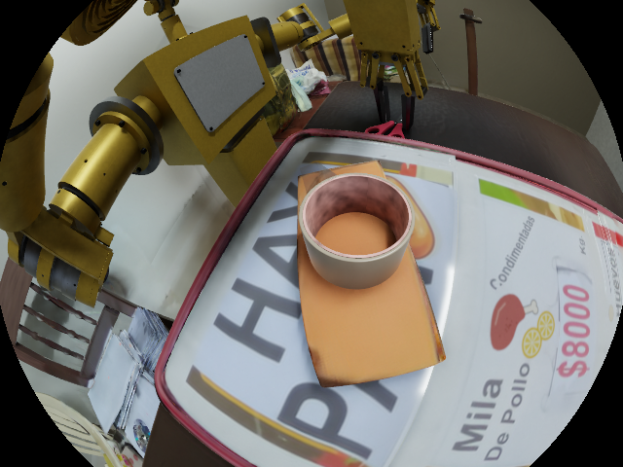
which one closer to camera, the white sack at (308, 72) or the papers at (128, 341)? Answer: The papers.
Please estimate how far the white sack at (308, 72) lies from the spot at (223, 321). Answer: 136.9 centimetres.
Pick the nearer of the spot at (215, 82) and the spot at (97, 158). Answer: The spot at (97, 158).
